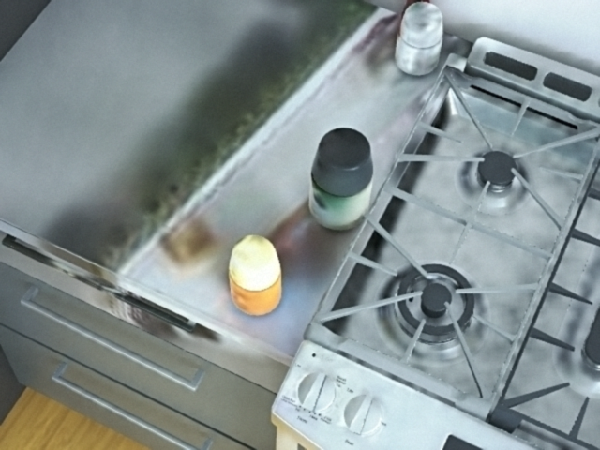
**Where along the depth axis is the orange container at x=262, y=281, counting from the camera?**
1.47m

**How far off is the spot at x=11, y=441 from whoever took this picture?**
2.37m

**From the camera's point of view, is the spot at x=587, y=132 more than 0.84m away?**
Yes

